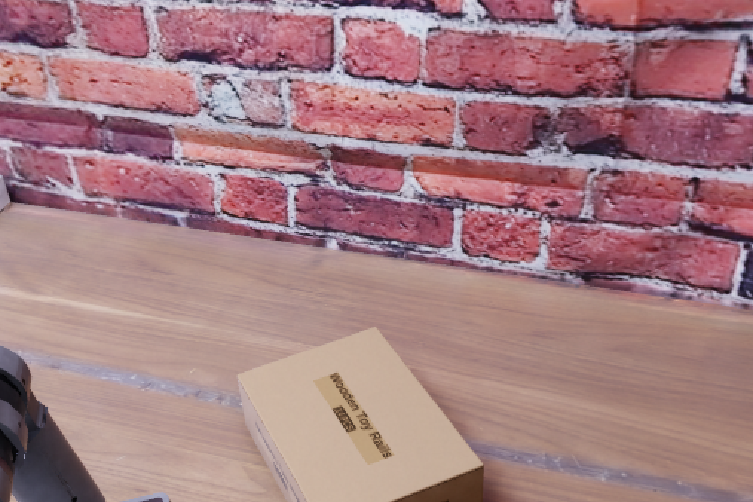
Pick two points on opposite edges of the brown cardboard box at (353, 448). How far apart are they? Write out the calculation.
Real size ≈ 15.6 cm
Edges: (280, 488), (436, 404)
Apparent size = √((436 - 280)² + (488 - 404)²) = 177 px
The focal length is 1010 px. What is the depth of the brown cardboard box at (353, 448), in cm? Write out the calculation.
Depth = focal length × real size / apparent size = 1010 × 15.6 / 177 = 89.0 cm
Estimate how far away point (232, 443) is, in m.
0.979
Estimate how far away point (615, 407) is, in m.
0.956
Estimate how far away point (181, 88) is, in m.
1.129
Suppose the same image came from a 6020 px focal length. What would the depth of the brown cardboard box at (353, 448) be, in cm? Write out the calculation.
Depth = focal length × real size / apparent size = 6020 × 15.6 / 177 = 530.6 cm
